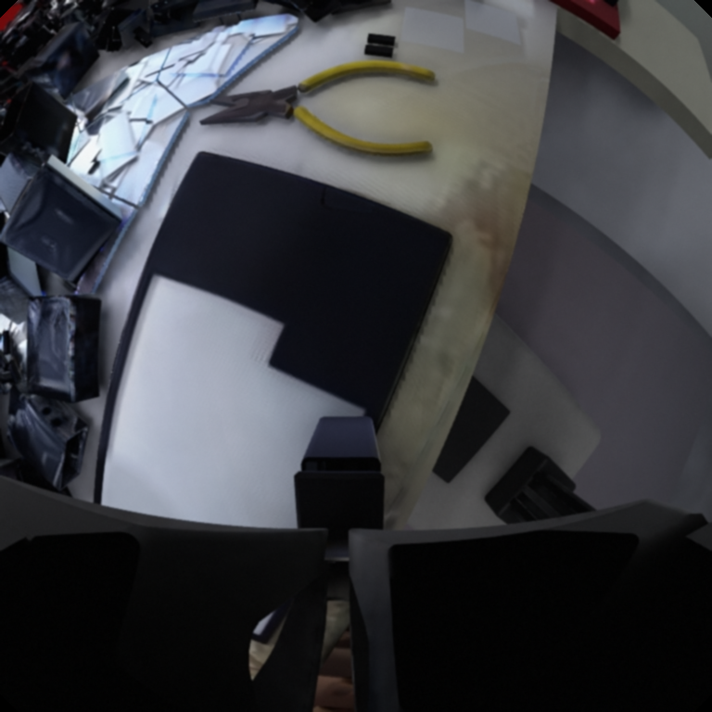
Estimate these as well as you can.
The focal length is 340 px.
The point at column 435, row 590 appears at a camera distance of 39 millimeters.
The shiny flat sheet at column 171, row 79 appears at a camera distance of 132 millimeters.
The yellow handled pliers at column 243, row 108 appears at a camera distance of 134 millimeters.
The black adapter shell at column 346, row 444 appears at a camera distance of 104 millimeters.
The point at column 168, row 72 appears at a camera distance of 132 millimeters.
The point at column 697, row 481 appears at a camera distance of 881 millimeters.
